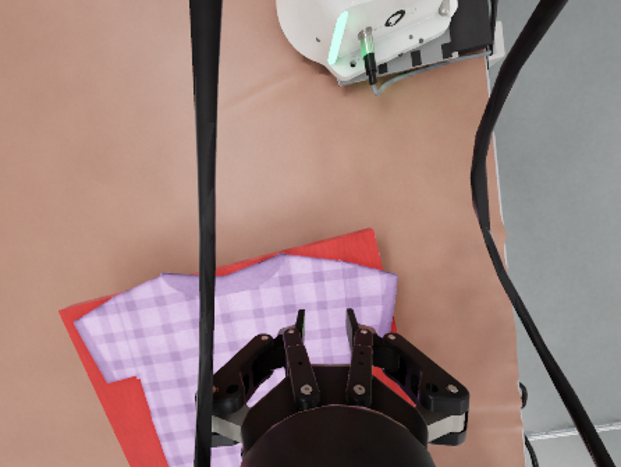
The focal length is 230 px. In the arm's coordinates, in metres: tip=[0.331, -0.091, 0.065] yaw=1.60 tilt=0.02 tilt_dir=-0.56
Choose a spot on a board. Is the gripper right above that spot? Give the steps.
Board: pixel (142, 434)
Spot straight below the gripper: (324, 285)
Offset right in the image ≈ -0.263 m
Offset up in the image ≈ -0.230 m
Image right, in the arm's axes = (cos(yaw), sin(yaw)) = (cos(1.60), sin(1.60)) = (-0.029, 1.000)
Image up, in the arm's axes = (-sin(yaw), cos(yaw)) = (-1.000, -0.029)
Move = offset right × image right + offset up × image up = -0.263 × (-0.029, 1.000) + (-0.230) × (-1.000, -0.029) = (0.238, -0.256) m
Target = tip + move = (0.331, -0.091) + (0.238, -0.256) = (0.569, -0.347) m
Distance to move = √(0.238² + (-0.256)²) = 0.350 m
Lined up (within 0.02 m)? 0.350 ≥ 0.02, so no
